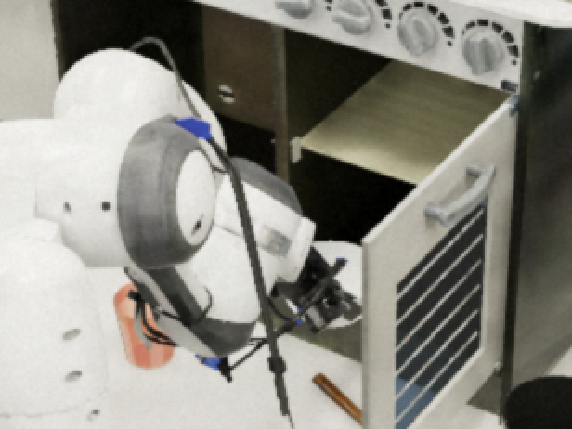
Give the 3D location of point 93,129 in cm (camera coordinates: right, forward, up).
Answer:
(-13.8, 124.5, 6.1)

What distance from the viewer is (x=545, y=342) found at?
77.38 inches

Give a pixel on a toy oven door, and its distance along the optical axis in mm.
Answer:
(441, 309), 1741 mm

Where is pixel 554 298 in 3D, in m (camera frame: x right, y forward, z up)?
(0.295, 1.945, -0.092)

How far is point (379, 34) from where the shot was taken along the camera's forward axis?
70.07 inches

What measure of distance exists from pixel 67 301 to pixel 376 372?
0.514 metres

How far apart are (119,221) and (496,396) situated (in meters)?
0.840

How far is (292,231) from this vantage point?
1636mm

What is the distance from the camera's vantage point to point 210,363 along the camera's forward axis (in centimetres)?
176.1

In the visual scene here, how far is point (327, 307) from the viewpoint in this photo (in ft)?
5.939

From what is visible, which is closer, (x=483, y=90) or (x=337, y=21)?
(x=337, y=21)

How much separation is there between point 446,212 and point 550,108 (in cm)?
22.3

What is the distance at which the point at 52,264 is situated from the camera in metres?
1.188

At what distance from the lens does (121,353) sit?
6.788ft

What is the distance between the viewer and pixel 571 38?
1.746m

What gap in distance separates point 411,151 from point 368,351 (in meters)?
0.397
